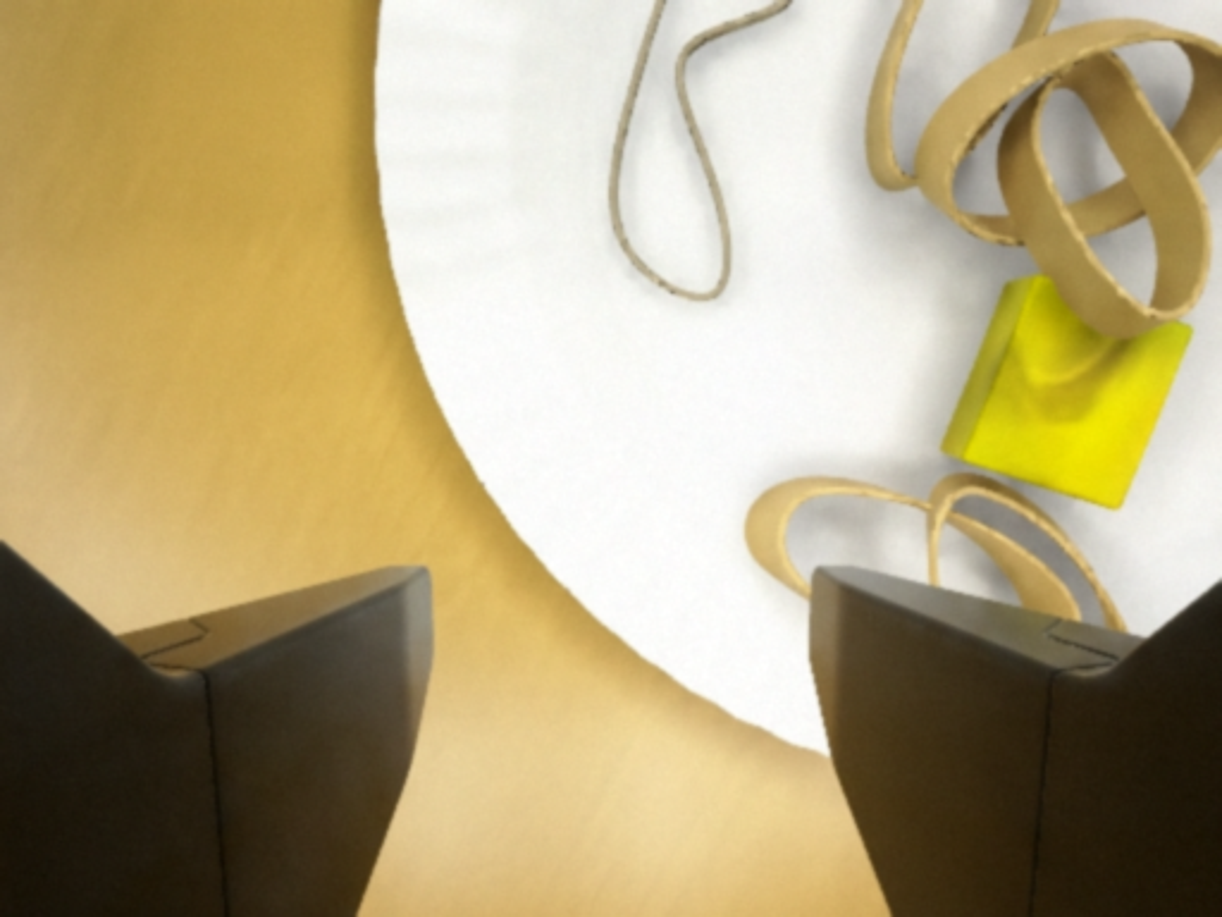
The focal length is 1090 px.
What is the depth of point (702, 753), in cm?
20.7
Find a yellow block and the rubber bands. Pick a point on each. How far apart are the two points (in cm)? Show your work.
Yellow block: pixel (1075, 395), depth ≈ 17.6 cm
Rubber bands: pixel (989, 485), depth ≈ 18.6 cm
Offset in the image plane ≈ 1.8 cm
Depth offset = 18.6 − 17.6 = 1.0 cm
Straight-line distance = √(offset in the image plane² + depth offset²) = √(1.8² + 1.0²) = 2.1 cm
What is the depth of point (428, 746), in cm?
20.8
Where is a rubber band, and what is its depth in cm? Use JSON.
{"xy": [996, 87], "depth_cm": 16.6}
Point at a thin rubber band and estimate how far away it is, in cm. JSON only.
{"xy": [707, 34], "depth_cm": 18.3}
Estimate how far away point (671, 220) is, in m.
0.192
